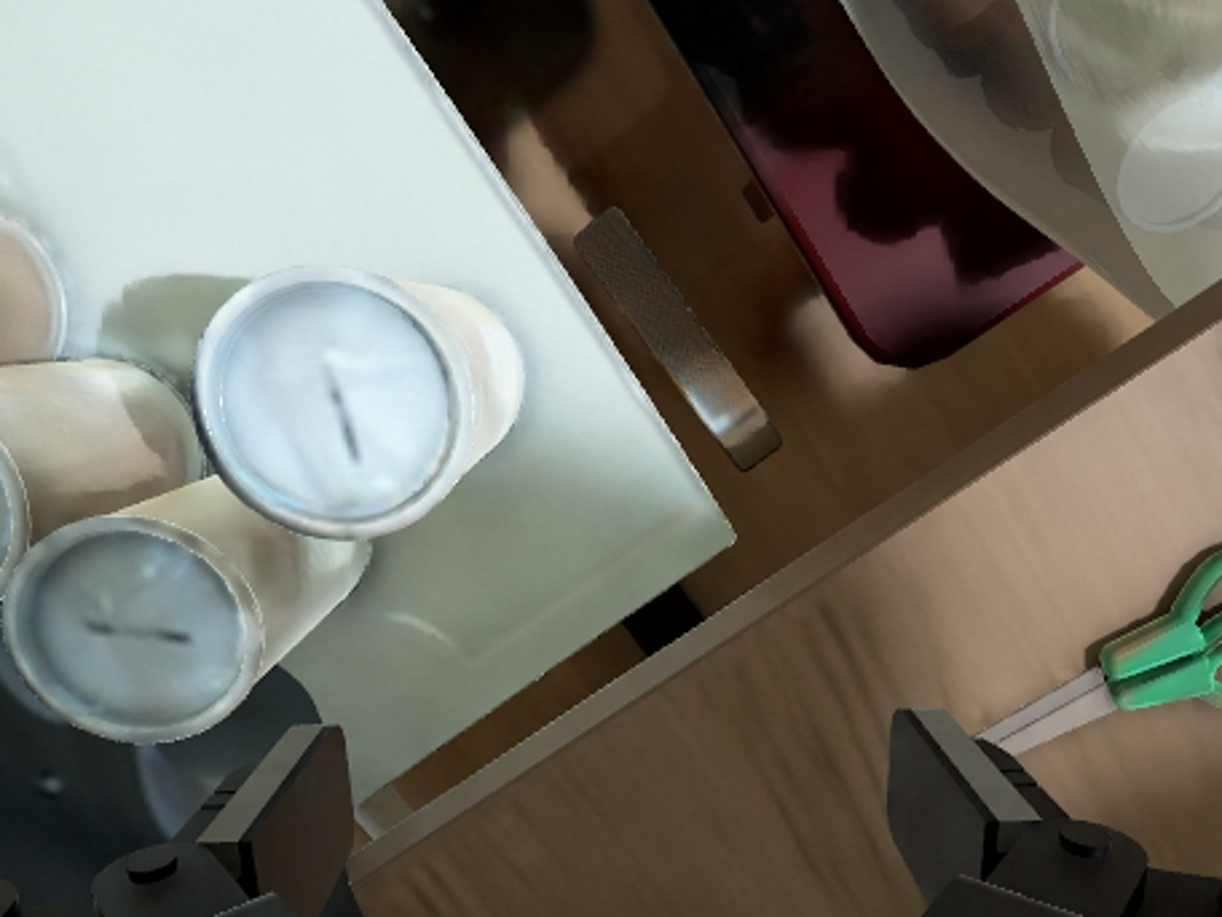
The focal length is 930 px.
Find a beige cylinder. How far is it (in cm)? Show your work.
Position in the image: (111, 609)
Edges: (103, 514), (262, 678)
Apparent span = sqrt((262 - 103)^2 + (678 - 514)^2) = 228 px
True span: about 5.9 cm
Depth = focal length * true span / apparent span = 930 * 5.9 / 228 = 24.1 cm
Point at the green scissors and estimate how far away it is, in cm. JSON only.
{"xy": [1145, 663], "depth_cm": 28.3}
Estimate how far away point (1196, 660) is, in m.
0.283
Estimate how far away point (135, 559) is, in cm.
24.8
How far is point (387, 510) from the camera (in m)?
0.239
